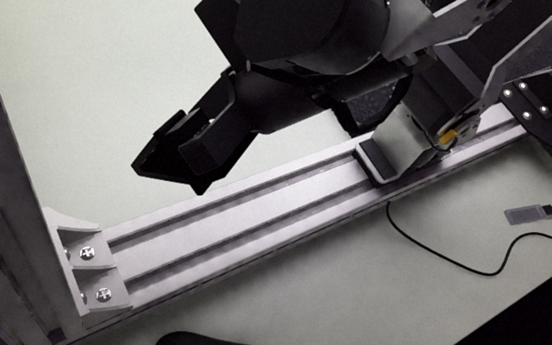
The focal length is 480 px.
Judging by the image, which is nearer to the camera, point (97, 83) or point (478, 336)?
point (97, 83)

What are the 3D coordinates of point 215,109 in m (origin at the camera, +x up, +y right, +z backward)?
(0.055, -0.053, -0.418)

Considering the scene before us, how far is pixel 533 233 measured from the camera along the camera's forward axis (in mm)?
606

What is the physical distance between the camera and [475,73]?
0.42 metres

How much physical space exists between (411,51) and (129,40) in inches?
17.87

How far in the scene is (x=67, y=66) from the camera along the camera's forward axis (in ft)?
1.85

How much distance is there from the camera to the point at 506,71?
1.426ft

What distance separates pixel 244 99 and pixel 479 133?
0.42 meters

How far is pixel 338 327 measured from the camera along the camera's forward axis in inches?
19.03

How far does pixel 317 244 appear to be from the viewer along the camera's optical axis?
1.725ft

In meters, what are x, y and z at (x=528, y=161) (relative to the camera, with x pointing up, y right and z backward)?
(0.015, 0.357, -0.676)

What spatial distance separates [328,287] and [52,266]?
0.31 metres

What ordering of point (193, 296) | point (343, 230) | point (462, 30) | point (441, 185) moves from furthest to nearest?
point (441, 185) → point (343, 230) → point (193, 296) → point (462, 30)

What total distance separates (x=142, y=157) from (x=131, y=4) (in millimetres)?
384

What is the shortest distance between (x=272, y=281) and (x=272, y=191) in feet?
0.31

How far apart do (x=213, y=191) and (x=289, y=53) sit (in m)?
0.28

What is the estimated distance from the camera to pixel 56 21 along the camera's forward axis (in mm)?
595

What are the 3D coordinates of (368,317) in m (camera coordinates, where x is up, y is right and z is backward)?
(-0.151, 0.096, -0.497)

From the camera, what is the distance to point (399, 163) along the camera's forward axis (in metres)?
0.52

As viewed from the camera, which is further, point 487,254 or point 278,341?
point 487,254

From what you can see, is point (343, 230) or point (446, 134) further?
point (343, 230)

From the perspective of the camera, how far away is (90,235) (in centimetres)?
42.2

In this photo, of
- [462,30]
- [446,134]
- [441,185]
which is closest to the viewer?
[462,30]
